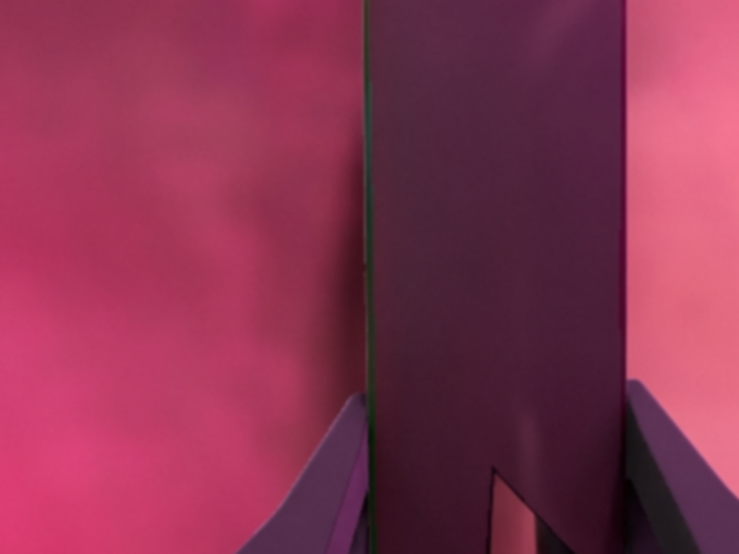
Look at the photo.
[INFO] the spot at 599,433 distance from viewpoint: 0.126 meters
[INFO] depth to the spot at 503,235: 0.128 meters
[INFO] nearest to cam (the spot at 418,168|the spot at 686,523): The spot at 686,523
